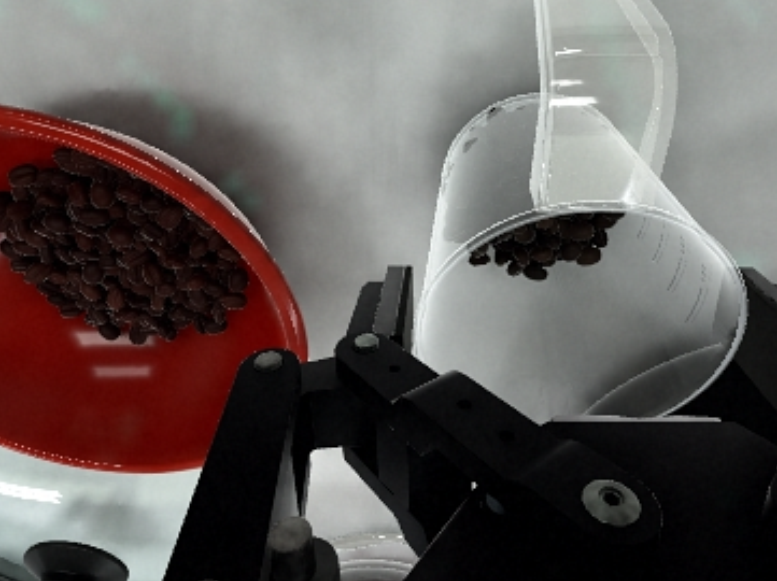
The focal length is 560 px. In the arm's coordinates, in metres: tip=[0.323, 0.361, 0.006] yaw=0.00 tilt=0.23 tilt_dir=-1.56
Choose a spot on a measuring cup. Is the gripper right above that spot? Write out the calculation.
Measuring cup: pixel (558, 338)
Going straight down, the gripper lands at: (543, 230)
Gap right in the image ~ 0.004 m
Gap up in the image ~ -0.027 m
Image right, in the arm's axes = (cos(yaw), sin(yaw)) = (cos(0.00), sin(0.00)) = (1.000, 0.000)
Image up, in the arm's axes = (-sin(yaw), cos(yaw)) = (0.000, 1.000)
Move = gap right * image right + gap up * image up = 0.004 * (1.000, 0.000) + (-0.027) * (0.000, 1.000) = (0.004, -0.027) m
New position = tip + move = (0.323, 0.361) + (0.004, -0.027) = (0.327, 0.334) m
Distance to move = sqrt(0.004**2 + (-0.027)**2) = 0.027 m
Lined up (within 0.02 m)? 0.027 >= 0.02, so no
